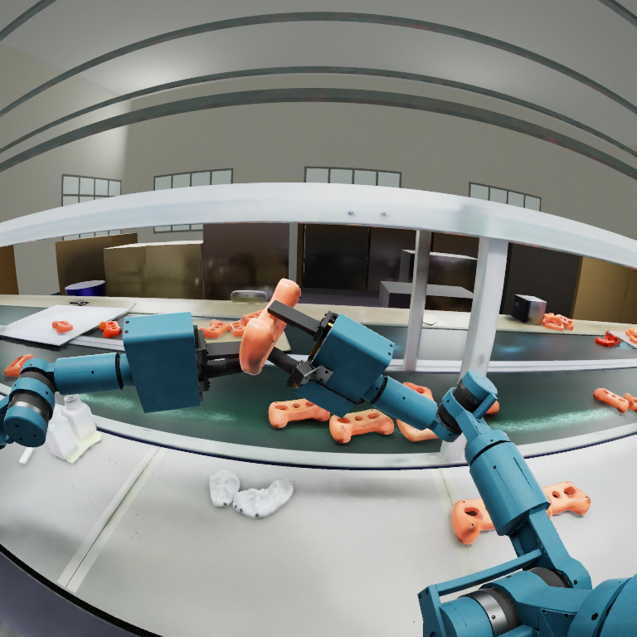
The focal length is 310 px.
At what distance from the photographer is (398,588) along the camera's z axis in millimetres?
305

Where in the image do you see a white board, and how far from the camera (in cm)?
[80,315], 132.9 cm

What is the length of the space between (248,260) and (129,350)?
1.830 metres

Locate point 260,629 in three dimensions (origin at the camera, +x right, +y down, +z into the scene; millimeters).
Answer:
(-72, 381, 242)

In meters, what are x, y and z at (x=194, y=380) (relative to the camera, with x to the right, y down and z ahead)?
(-0.158, 0.079, 0.371)

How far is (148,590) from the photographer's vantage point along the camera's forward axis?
26.4cm

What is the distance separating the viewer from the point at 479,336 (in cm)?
48.1

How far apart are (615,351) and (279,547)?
1.807m

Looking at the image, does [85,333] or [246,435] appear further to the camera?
[85,333]

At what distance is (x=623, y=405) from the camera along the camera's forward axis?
618 millimetres

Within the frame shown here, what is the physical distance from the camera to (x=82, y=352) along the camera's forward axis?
958 mm

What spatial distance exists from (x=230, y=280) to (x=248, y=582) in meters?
1.969

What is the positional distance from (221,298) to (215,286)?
96mm

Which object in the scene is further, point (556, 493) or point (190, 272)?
point (190, 272)

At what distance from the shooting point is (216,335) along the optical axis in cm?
115.3

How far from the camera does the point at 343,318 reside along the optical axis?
0.395m

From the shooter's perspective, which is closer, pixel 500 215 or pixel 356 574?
pixel 356 574

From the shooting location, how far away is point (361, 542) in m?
0.390
